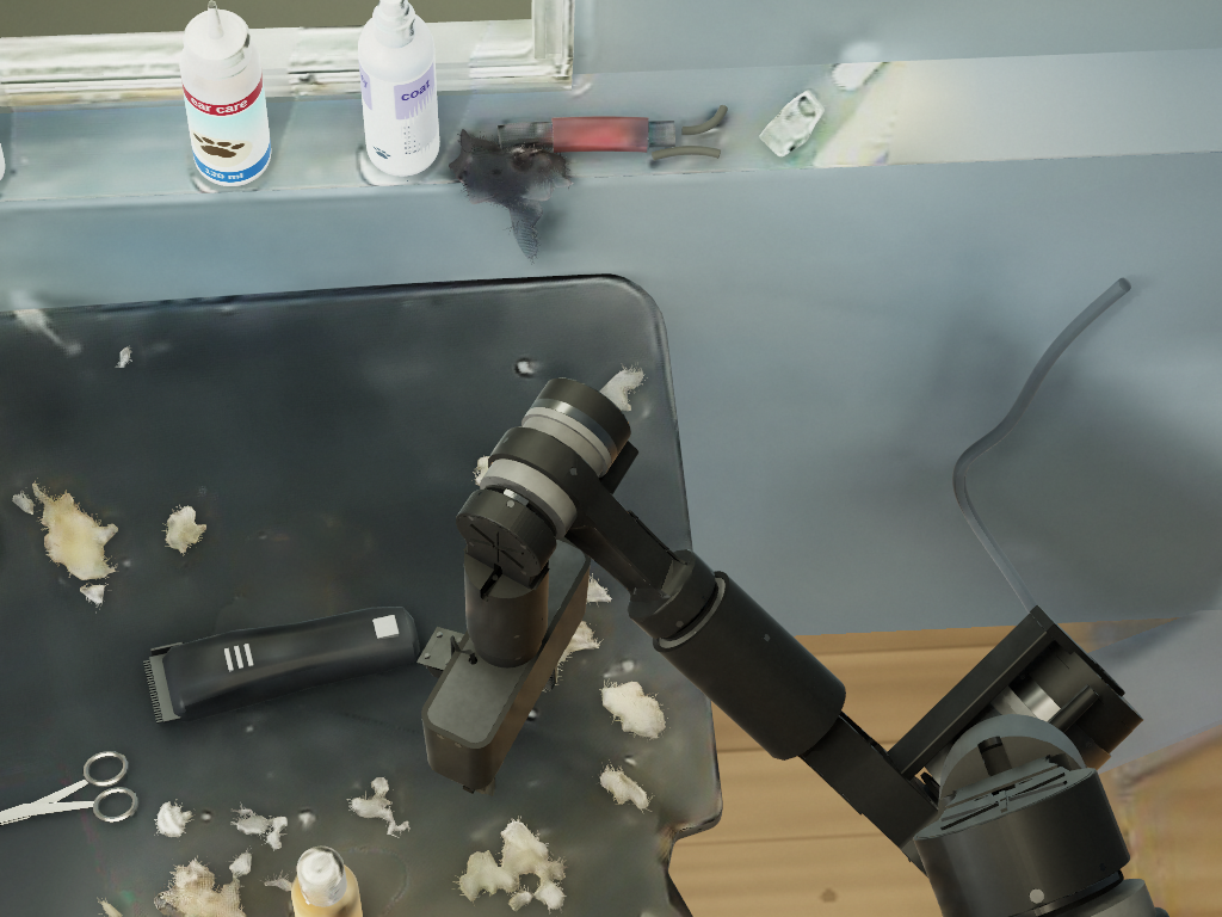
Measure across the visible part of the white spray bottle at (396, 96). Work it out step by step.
Physical size ≈ 4.8 cm
Edges: (361, 99), (436, 93)
Size in the image = √((436 − 361)² + (99 − 93)²) = 75 px
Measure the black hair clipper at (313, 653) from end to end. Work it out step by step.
Physical size ≈ 17.7 cm
Edges: (149, 689), (416, 632)
Size in the image = √((416 − 149)² + (689 − 632)²) = 273 px
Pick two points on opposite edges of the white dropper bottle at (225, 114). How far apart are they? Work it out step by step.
Physical size ≈ 5.1 cm
Edges: (187, 119), (266, 110)
Size in the image = √((266 − 187)² + (119 − 110)²) = 80 px
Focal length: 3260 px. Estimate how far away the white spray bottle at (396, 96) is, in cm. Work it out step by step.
Distance from the camera = focal length × physical size / size in the image = 3260 × 4.8 / 75 = 208.6 cm
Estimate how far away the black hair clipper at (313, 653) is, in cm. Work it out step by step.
Distance from the camera = focal length × physical size / size in the image = 3260 × 17.7 / 273 = 211.4 cm
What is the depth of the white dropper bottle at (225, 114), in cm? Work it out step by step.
Distance from the camera = focal length × physical size / size in the image = 3260 × 5.1 / 80 = 207.8 cm
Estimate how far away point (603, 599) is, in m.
2.171
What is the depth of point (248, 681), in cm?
210.4
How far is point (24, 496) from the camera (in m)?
2.193
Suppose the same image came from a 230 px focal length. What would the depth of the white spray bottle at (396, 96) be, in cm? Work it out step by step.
Distance from the camera = focal length × physical size / size in the image = 230 × 4.8 / 75 = 14.7 cm
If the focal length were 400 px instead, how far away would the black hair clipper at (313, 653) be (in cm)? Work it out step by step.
Distance from the camera = focal length × physical size / size in the image = 400 × 17.7 / 273 = 25.9 cm
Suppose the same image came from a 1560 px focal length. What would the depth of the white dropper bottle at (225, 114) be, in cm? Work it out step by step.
Distance from the camera = focal length × physical size / size in the image = 1560 × 5.1 / 80 = 99.4 cm
